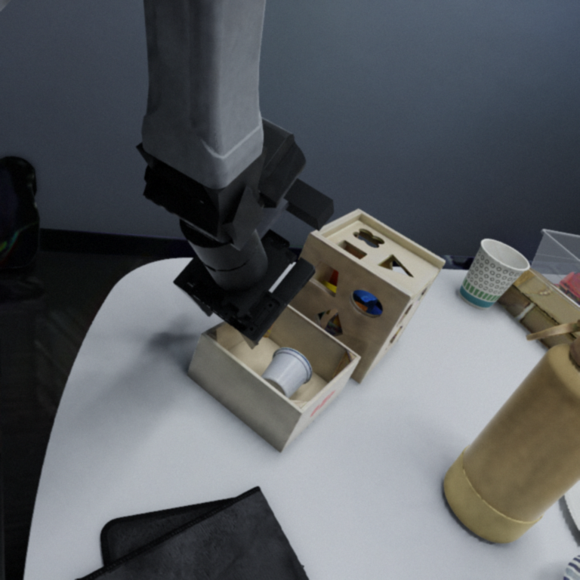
**Point [13, 538] from the paper cup at pixel [479, 283], distance?**
approx. 103.4 centimetres

**Compute the depth of the paper cup at pixel [479, 283] in camera coordinates.**
approx. 90.3 centimetres

**Compare point [186, 32] with the tan water bottle at pixel [496, 494]: which one is closer to the camera?**
point [186, 32]

**I want to know how far point [186, 32] is from the tan water bottle at pixel [496, 494].**
approx. 47.1 centimetres

